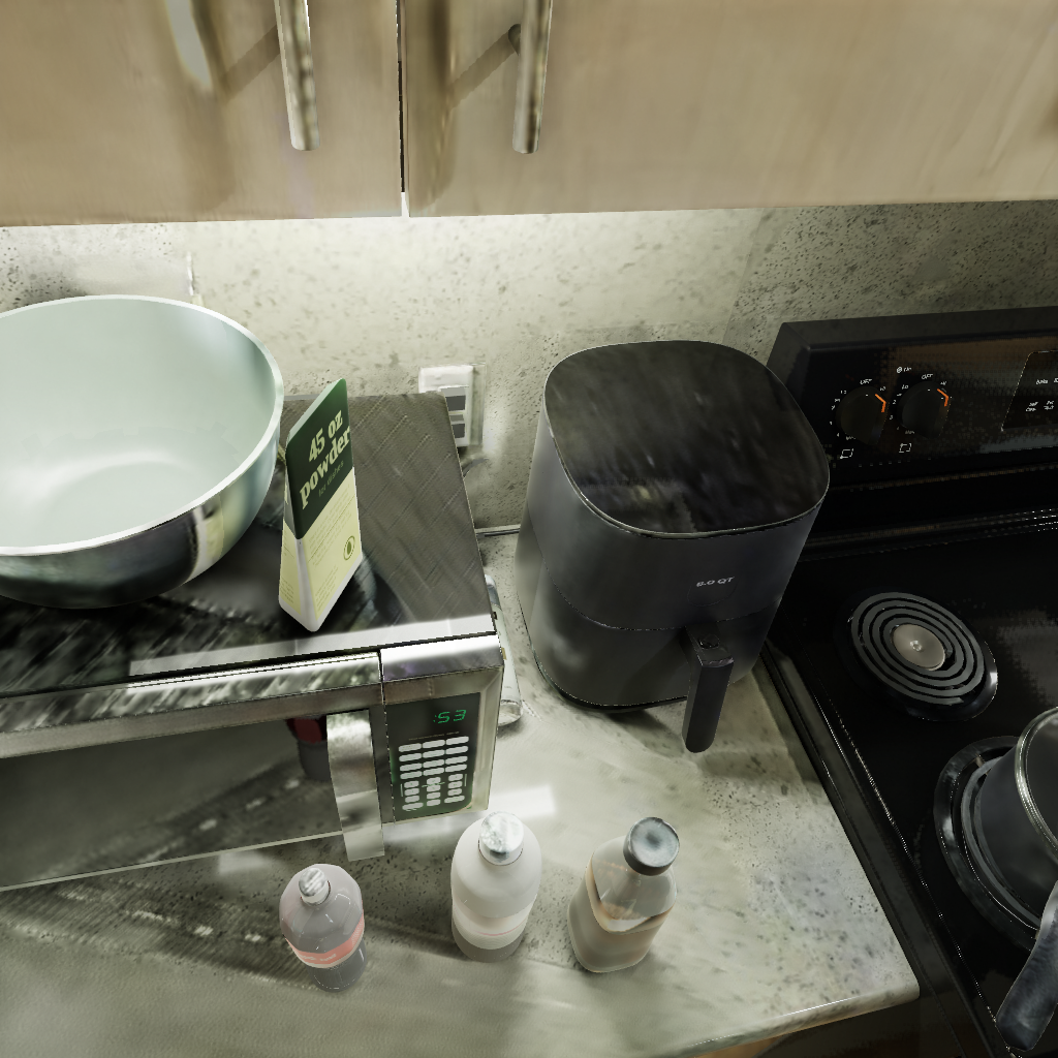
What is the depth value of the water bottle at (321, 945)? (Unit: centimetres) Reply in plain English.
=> About 59cm.
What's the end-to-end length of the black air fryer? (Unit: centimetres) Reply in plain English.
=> It's 41cm long.
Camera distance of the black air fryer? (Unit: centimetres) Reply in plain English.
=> Roughly 75cm.
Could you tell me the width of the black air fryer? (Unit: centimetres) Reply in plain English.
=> Somewhere near 27cm.
